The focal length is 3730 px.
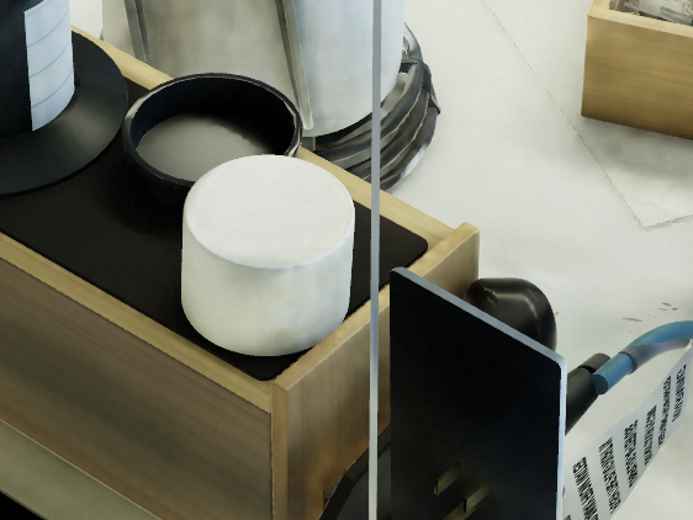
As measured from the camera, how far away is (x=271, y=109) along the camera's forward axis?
1439 millimetres

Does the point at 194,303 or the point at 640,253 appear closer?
the point at 194,303

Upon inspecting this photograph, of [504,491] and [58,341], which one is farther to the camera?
[58,341]

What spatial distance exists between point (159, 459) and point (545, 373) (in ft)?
0.890

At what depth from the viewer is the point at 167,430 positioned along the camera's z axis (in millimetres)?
1394

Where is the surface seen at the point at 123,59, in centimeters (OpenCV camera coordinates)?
(-8.8, -7.9, 148.0)

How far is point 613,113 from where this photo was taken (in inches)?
68.79

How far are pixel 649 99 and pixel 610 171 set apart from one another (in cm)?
4.0

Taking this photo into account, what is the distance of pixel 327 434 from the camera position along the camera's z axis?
4.489ft

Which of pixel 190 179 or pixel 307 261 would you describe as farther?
pixel 190 179

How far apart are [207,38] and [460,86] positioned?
0.557 ft

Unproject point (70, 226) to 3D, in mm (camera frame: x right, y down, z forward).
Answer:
(-103, -13, 1401)

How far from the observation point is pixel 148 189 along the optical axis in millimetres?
1408

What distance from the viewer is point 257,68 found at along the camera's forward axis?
1653mm

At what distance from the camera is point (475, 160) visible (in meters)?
1.733

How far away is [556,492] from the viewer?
47.40 inches

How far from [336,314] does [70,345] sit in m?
0.114
